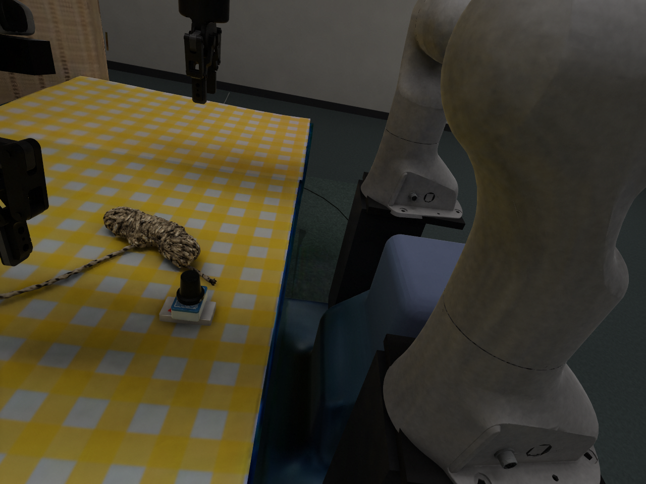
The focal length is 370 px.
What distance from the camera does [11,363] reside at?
0.362m

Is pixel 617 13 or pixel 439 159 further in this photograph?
pixel 439 159

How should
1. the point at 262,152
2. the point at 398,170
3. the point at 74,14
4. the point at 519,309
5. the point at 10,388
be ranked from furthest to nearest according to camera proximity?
1. the point at 74,14
2. the point at 262,152
3. the point at 398,170
4. the point at 10,388
5. the point at 519,309

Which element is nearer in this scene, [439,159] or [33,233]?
[33,233]

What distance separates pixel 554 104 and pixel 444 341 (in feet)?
0.699

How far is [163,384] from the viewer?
371 mm

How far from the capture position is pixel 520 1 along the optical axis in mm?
160

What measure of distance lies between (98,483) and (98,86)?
110.0 cm

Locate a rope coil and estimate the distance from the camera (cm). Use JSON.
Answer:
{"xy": [121, 225], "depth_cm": 52.8}

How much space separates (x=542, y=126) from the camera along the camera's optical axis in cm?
17.1

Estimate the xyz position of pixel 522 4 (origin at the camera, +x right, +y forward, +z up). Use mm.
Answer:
(86, 159, 103)

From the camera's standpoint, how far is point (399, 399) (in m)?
0.372

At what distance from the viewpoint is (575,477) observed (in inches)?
13.95

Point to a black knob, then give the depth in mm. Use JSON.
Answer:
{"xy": [186, 296], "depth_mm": 416}

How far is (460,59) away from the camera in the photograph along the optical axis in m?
0.186

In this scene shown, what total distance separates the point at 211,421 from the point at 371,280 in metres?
0.570

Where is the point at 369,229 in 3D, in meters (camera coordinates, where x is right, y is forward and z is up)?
(0.099, 0.787, 0.026)

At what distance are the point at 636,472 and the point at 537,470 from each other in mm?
1288

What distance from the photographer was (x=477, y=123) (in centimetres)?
18.9
